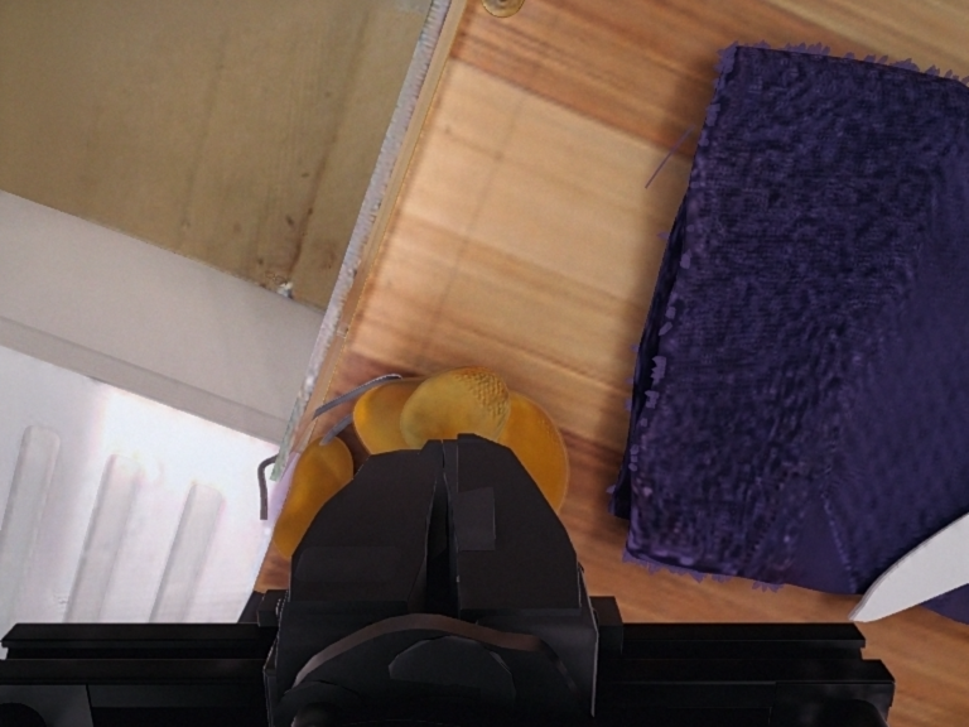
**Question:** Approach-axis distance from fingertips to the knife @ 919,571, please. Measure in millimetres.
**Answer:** 28mm or so.

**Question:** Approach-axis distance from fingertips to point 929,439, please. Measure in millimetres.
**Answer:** 31mm or so.

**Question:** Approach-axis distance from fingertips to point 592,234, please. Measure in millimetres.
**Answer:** 38mm or so.

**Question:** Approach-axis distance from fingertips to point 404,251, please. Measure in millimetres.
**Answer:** 39mm or so.

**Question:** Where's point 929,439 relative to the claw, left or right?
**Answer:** Right!

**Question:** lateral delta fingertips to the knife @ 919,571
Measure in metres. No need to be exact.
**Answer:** Roughly 0.10m to the right.

